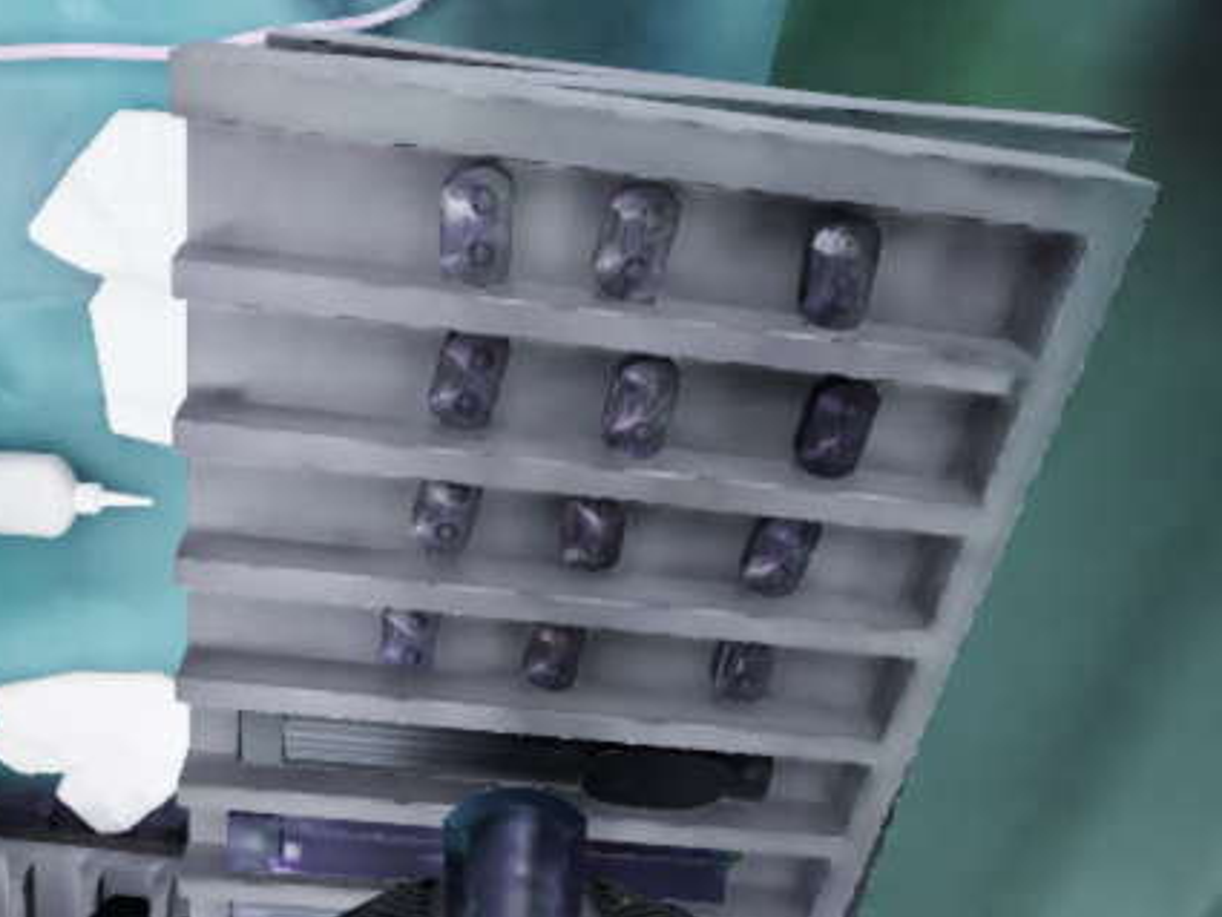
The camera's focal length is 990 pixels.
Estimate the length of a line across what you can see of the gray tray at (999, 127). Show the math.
Real span ≈ 18.2 cm
Edges: (279, 26), (1132, 147)
Span in pixels = √((1132 - 279)² + (147 - 26)²) = 862 px
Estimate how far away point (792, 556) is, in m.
0.214
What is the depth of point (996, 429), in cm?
20.1
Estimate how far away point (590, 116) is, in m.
0.167
